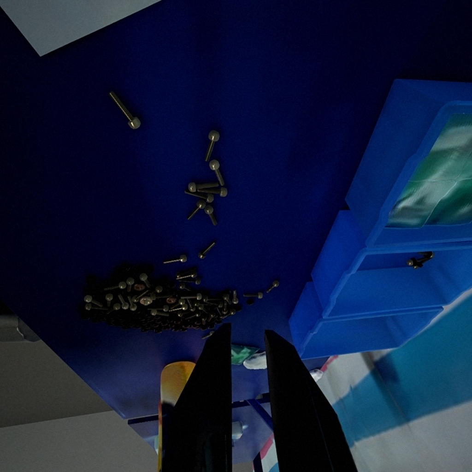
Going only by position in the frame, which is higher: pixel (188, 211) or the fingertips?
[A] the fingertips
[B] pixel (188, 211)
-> [B]
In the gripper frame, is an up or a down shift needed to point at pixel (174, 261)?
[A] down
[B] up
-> [A]
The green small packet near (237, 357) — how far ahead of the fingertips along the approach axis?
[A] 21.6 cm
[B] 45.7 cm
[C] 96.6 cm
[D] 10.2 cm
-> [A]
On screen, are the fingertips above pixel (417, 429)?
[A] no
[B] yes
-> [B]
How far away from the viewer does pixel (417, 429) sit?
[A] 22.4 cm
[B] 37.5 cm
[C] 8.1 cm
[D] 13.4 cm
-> [B]
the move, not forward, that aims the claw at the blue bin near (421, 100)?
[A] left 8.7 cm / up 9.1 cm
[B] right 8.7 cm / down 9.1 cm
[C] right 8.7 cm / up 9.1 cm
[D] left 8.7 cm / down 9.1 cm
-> [C]
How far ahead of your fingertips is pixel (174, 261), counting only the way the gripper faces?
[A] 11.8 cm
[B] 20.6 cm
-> [A]
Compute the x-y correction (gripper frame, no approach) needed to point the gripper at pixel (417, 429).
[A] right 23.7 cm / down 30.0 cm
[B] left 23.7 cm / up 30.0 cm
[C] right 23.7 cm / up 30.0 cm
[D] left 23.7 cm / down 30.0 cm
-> [A]
